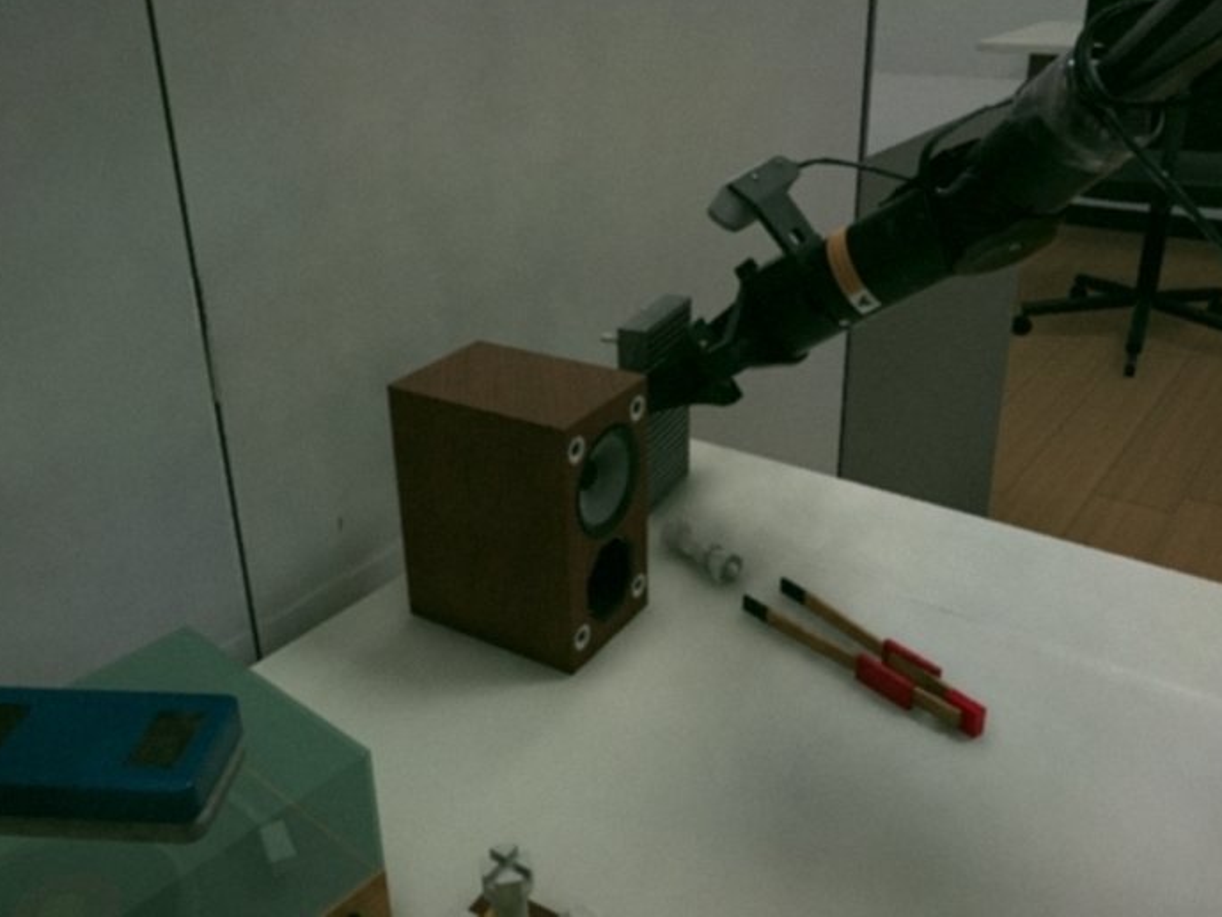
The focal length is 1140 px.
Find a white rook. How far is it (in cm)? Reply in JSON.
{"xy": [502, 862], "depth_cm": 44.6}
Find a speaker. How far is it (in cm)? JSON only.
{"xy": [504, 437], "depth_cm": 60.1}
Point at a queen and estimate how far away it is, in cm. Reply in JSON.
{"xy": [722, 564], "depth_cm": 70.8}
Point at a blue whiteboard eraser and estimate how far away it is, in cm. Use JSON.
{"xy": [110, 760], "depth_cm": 40.9}
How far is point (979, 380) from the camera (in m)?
2.010
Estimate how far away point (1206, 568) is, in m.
2.080
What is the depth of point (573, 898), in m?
0.494
